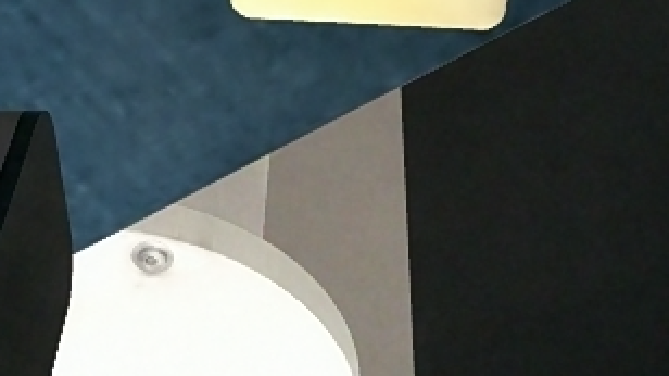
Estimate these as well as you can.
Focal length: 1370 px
(1) how far away is pixel column 594, row 190 from the camera in this shot
In centimeters, please. Just the number.
Solution: 40.7
(2) Along the viewing direction, how far away is pixel column 246, row 159? In centimeters, please. Just the number.
Solution: 24.0
(3) distance camera pixel column 465, row 348
In centimeters, please. Just the number.
Solution: 39.0
(4) I need to know which is nearer the camera, pixel column 253, row 94 or pixel column 667, row 7.
Solution: pixel column 253, row 94
(5) Pixel column 253, row 144 closer than pixel column 487, row 135? Yes or no?
Solution: yes
